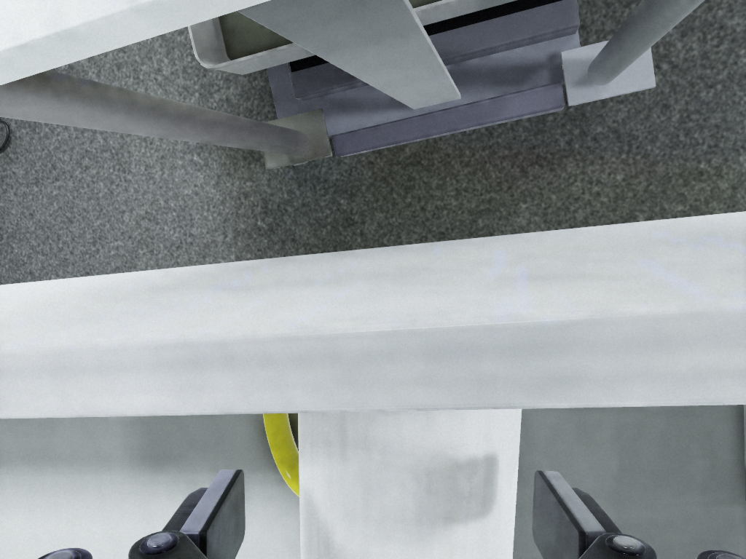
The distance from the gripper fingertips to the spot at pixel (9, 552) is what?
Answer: 28.4 cm
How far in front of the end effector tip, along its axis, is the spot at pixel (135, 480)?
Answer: 11.3 cm
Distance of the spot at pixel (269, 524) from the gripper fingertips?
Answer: 13.0 cm
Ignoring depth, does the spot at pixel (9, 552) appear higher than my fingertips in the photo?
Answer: no
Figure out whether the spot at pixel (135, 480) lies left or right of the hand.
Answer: left
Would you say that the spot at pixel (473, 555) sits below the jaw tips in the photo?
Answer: yes
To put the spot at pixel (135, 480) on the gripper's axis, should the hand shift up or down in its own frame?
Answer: down
